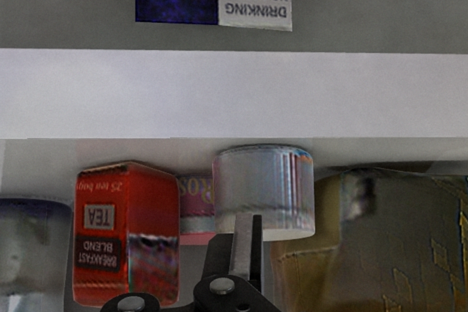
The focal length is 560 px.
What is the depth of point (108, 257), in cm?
26.4
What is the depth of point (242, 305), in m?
0.114
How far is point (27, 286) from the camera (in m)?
0.349
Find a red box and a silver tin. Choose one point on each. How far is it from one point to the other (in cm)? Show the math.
Red box: at (148, 215), depth ≈ 27.2 cm
Silver tin: at (234, 177), depth ≈ 24.9 cm
Offset across the image ≈ 4.7 cm
Depth offset = 27.2 - 24.9 = 2.3 cm
Distance = √(offset across the image² + depth offset²) = √(4.7² + 2.3²) = 5.2 cm
